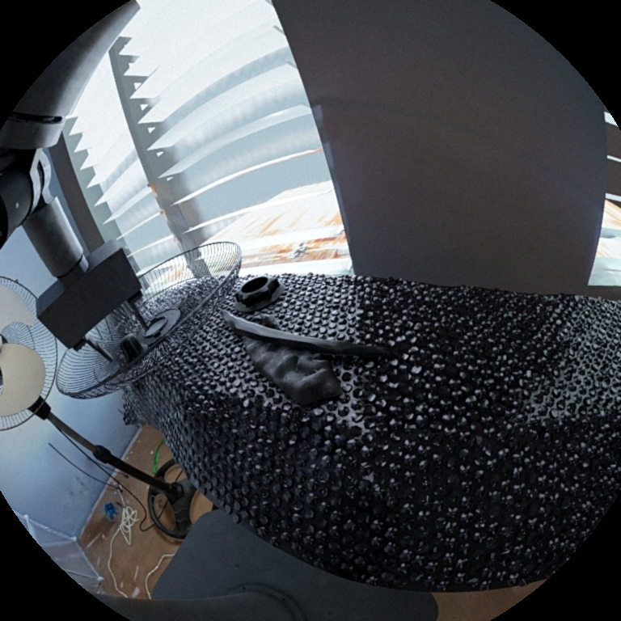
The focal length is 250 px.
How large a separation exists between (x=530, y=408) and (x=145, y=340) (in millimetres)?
529

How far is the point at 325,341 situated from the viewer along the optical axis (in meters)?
0.239

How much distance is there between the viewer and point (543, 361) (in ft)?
0.493

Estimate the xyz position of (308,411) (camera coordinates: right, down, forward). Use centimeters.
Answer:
(-0.2, 8.8, 20.2)

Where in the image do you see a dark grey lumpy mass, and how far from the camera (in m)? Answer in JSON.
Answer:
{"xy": [297, 378], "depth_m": 0.219}

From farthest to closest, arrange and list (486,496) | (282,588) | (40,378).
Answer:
(40,378) > (282,588) > (486,496)

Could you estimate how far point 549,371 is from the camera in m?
0.140

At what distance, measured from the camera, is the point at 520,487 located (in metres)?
0.095

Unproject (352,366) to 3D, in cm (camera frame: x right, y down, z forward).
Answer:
(3.9, 5.3, 22.6)

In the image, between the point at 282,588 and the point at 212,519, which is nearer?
the point at 282,588

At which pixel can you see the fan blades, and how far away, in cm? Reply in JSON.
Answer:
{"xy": [39, 367], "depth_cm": 33.6}

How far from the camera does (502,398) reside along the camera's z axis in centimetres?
14.7

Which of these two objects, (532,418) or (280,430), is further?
(280,430)

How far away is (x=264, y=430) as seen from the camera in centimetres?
20.1

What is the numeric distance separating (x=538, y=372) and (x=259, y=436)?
0.858ft

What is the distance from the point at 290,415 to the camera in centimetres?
20.4

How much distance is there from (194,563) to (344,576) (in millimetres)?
538

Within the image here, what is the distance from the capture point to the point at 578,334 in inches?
5.93

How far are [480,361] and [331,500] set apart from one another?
16.8cm
